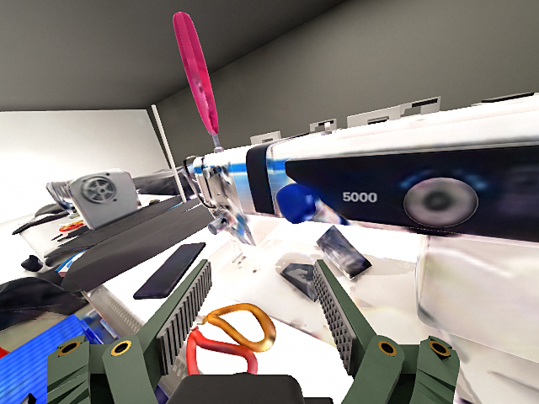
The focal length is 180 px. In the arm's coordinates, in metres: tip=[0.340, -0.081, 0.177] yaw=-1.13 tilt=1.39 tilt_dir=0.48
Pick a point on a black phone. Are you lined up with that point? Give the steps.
Black phone: at (164, 279)
Going straight down, the gripper lands at: (288, 358)
Gap right in the image ~ -0.242 m
Gap up in the image ~ 0.157 m
Image right, in the arm's axes = (cos(yaw), sin(yaw)) = (cos(-1.13), sin(-1.13)) = (0.427, -0.904)
Image up, in the arm's axes = (-sin(yaw), cos(yaw)) = (0.904, 0.427)
Move = gap right * image right + gap up * image up = -0.242 * (0.427, -0.904) + 0.157 * (0.904, 0.427) = (0.039, 0.286) m
Goal = tip + move = (0.340, -0.081) + (0.039, 0.286) = (0.379, 0.205) m
Distance to move = sqrt(0.039**2 + 0.286**2) = 0.289 m
Lined up (within 0.02 m)? 0.289 >= 0.02, so no
